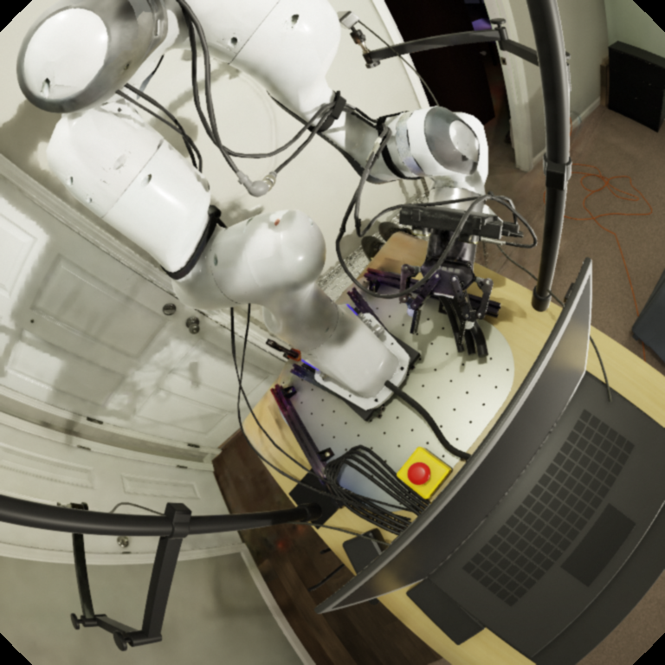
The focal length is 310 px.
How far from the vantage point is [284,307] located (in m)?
0.404

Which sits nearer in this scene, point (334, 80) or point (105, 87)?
point (105, 87)

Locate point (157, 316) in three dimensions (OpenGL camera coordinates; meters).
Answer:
(-0.777, 0.071, -1.216)

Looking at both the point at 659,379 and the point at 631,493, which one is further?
the point at 659,379

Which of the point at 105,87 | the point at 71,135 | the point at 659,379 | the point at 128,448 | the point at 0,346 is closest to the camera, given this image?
the point at 105,87

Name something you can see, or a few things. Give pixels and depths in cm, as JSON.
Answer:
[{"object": "aluminium rail", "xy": [310, 450], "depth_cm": 62.1}, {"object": "emergency stop button", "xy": [423, 474], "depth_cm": 43.6}, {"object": "laptop", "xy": [561, 539], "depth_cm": 28.5}]

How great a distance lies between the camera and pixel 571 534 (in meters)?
0.279

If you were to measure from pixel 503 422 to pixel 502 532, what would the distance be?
0.288m

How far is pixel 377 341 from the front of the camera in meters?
0.561

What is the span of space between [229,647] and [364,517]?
151.7cm

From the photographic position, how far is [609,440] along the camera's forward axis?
0.306 meters

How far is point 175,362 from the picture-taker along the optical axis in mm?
1419

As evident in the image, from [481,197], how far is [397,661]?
6.967 feet

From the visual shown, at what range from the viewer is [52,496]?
2.925 feet

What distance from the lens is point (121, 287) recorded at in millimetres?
1030

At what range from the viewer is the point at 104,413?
134.2 cm

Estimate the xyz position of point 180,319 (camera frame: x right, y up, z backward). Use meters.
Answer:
(-0.690, 0.057, -1.287)

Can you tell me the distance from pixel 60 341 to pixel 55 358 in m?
0.105
